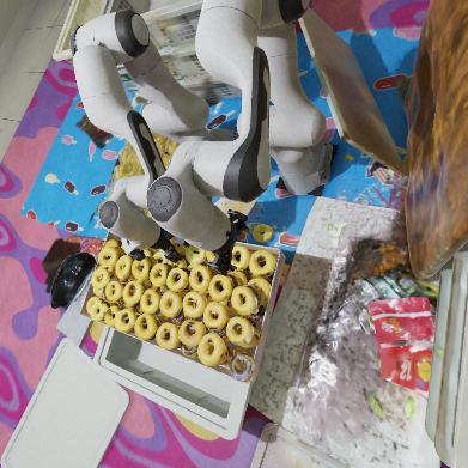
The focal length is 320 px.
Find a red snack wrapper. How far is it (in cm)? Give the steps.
Position in the image: (405, 316)
Edges: (399, 298), (402, 339)
Size in the image = sqrt((402 - 399)**2 + (339 - 298)**2) = 41 px
Real size ~ 11.1 cm
Distance from the camera = focal length * real size / size in the image = 320 * 11.1 / 41 = 86.6 cm
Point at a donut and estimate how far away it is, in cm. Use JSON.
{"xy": [243, 310], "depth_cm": 88.2}
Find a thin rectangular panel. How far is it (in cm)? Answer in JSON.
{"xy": [370, 126], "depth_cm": 100.0}
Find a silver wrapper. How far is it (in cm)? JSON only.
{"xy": [359, 295], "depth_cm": 97.7}
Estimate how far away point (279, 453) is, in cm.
99.0
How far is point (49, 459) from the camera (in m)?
1.36
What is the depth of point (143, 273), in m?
1.07
